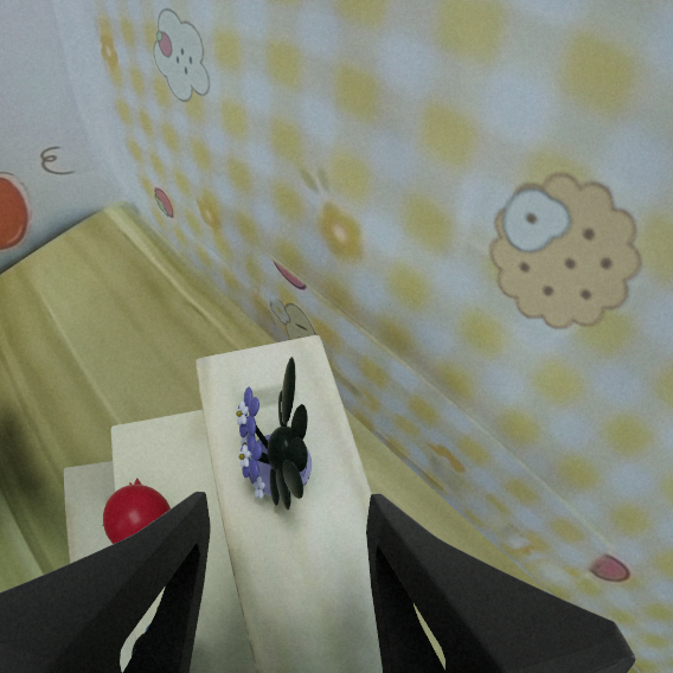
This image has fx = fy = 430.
tool tip to the spot at (287, 525), in tool frame
In centimetres, please.

left 0.1 cm; down 4.6 cm; forward 4.4 cm

How far must the fingertips go to be at the spot at (149, 306), in centimetres?

roughly 37.2 cm

With 2 cm more along my pointing direction, would I still be short of the spot at (305, 534)?

yes

Lateral shift needed to align the end effector with the spot at (305, 534), in centimetres?

right 0.6 cm

